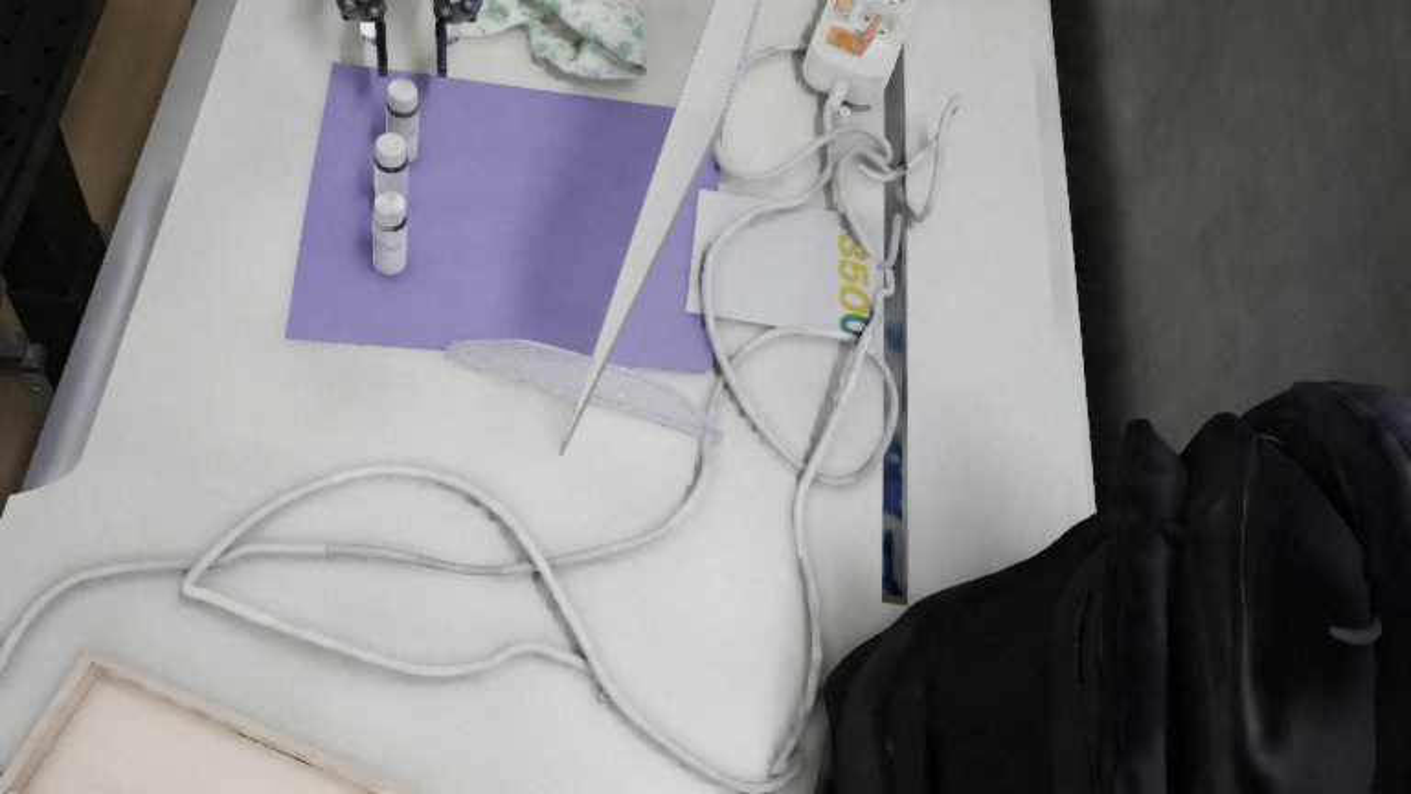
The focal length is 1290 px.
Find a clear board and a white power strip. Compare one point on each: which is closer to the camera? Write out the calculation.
Clear board: at (702, 131), depth ≈ 68.1 cm
White power strip: at (857, 30), depth ≈ 111.9 cm
Compare the depths: 68.1 < 111.9
Closer to the camera: clear board
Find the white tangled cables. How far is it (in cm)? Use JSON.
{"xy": [733, 173], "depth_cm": 104.9}
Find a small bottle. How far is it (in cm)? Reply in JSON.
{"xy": [386, 236], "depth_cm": 91.2}
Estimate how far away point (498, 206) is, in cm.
101.0
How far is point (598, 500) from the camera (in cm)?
91.4
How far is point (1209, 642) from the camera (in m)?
0.517
